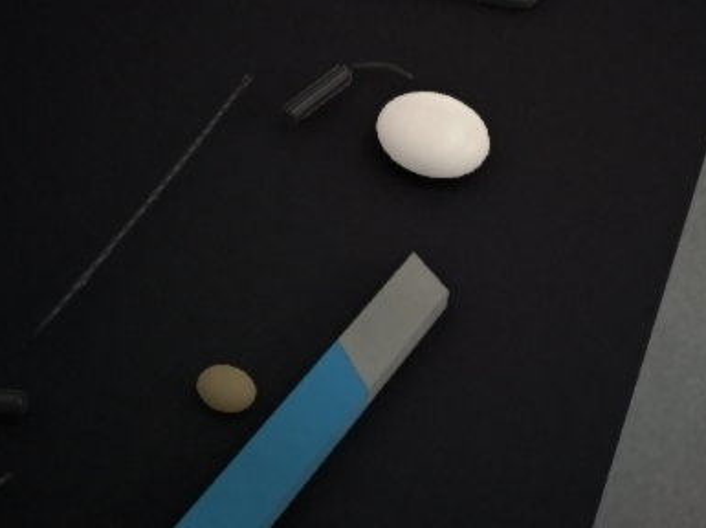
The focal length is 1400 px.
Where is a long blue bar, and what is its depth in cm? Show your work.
Pixel: (308, 407)
Edge pixels: (293, 388), (344, 433)
Size in the image = sqrt((344 - 293)^2 + (433 - 388)^2) = 68 px
True size ≈ 2.9 cm
Depth = focal length * true size / size in the image = 1400 * 2.9 / 68 = 59.7 cm
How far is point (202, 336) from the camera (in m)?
0.62
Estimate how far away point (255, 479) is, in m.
0.57
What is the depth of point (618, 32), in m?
0.74
